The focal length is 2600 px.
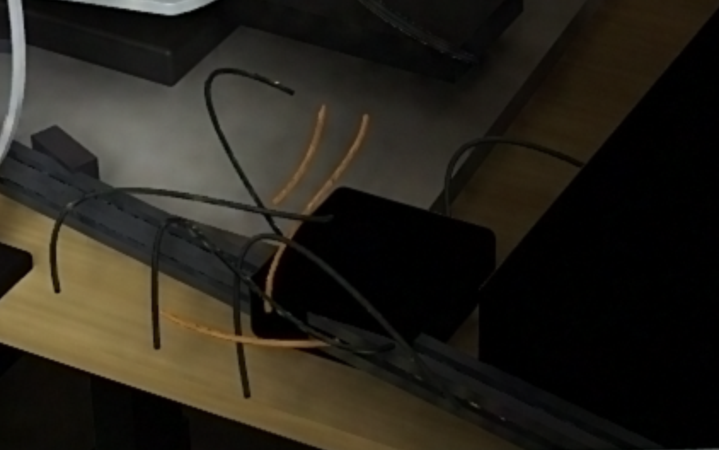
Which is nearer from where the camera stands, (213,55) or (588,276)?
(588,276)

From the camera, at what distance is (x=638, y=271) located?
150.7cm

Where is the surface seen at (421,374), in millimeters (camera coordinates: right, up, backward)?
(37, -88, -1529)

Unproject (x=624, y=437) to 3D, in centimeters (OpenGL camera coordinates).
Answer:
(15.0, -12.0, -147.1)

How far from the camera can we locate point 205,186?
5.653ft

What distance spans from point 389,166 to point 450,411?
0.259 m

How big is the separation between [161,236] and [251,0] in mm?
271

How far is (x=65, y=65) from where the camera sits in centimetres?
184.7

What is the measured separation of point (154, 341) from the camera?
1555mm

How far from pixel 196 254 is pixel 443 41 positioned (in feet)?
0.813

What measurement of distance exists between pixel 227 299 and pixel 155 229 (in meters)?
0.069

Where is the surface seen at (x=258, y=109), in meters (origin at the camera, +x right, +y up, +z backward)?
(-0.070, 0.079, -1.797)

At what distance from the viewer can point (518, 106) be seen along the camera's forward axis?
182.0 centimetres

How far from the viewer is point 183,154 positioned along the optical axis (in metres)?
1.754

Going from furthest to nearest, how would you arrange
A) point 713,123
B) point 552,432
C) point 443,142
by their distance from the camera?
point 443,142 > point 713,123 > point 552,432

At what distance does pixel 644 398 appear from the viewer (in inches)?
58.24

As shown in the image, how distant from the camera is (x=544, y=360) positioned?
1.502 metres

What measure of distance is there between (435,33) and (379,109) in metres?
0.066

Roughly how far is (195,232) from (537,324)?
23.4 centimetres

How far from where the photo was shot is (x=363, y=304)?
1534 millimetres

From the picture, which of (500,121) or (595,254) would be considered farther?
(500,121)

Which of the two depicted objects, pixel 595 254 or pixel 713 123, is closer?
pixel 595 254

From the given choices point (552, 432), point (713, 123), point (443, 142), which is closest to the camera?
point (552, 432)
